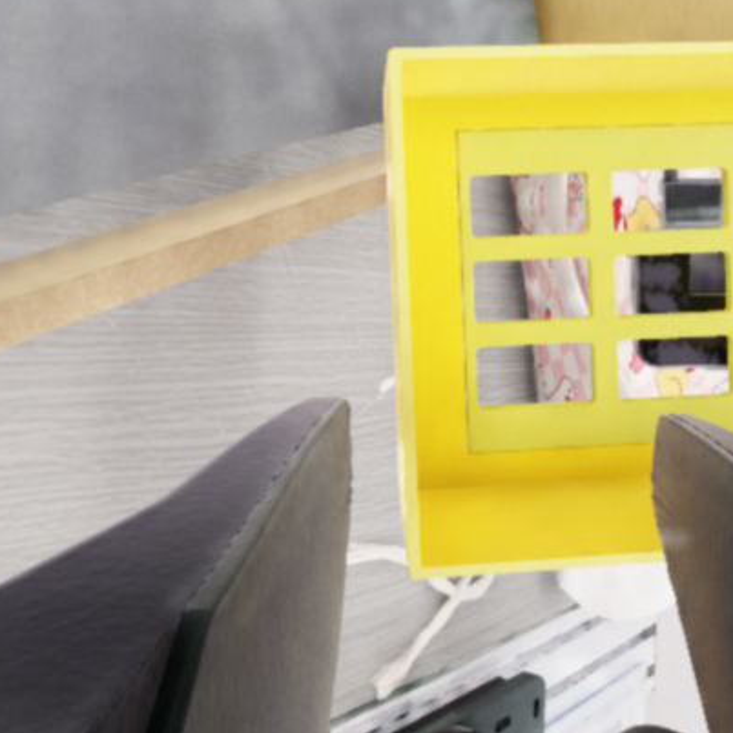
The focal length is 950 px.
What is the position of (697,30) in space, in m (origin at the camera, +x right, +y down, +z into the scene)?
(0.134, -0.136, 0.361)

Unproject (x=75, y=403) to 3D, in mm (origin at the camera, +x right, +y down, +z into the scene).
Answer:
(-99, 11, 340)

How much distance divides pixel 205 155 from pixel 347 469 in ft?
0.63

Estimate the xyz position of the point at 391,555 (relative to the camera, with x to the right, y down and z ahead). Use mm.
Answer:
(13, 90, 478)

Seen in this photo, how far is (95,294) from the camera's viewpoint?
8.78 inches

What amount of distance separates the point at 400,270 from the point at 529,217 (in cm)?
43.1

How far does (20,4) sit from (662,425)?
0.20m

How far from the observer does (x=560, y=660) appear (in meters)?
0.63

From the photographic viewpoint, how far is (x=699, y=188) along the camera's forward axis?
0.872 ft

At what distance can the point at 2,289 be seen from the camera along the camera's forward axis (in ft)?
0.73

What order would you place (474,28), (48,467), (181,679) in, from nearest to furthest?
(181,679) < (48,467) < (474,28)

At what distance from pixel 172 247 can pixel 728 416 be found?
144 mm

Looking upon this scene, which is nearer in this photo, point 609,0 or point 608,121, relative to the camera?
point 608,121

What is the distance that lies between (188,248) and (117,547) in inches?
7.53

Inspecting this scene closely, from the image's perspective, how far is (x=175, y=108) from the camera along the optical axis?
26.7cm

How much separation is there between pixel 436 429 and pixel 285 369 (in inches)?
10.70

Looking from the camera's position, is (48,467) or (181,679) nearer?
(181,679)

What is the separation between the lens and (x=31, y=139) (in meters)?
0.24

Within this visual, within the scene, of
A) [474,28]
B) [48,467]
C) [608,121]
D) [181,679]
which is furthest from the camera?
[474,28]

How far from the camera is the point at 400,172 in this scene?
0.359ft

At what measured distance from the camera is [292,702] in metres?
0.07

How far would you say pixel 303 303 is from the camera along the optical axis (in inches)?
16.56
